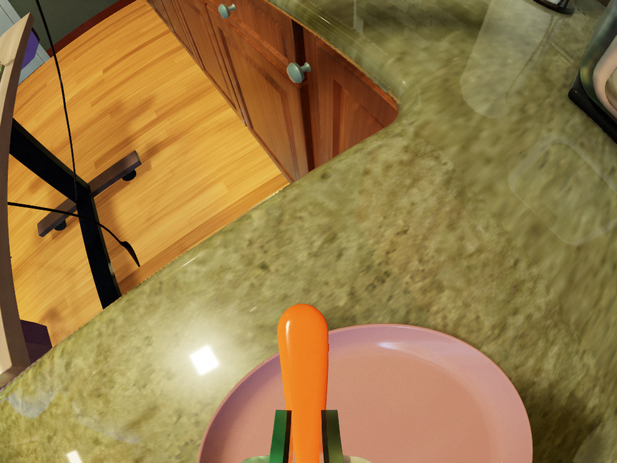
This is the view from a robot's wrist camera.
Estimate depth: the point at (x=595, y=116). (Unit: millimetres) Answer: 210 mm from the camera.
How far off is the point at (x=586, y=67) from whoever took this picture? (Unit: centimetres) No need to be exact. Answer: 19 cm, roughly.
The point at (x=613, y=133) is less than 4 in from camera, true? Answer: no
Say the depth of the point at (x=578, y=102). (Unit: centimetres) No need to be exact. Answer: About 22 cm from the camera.
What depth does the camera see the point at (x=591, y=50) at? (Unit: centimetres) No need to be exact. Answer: Estimated at 18 cm.
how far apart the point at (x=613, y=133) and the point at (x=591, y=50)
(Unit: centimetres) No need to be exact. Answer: approx 8 cm
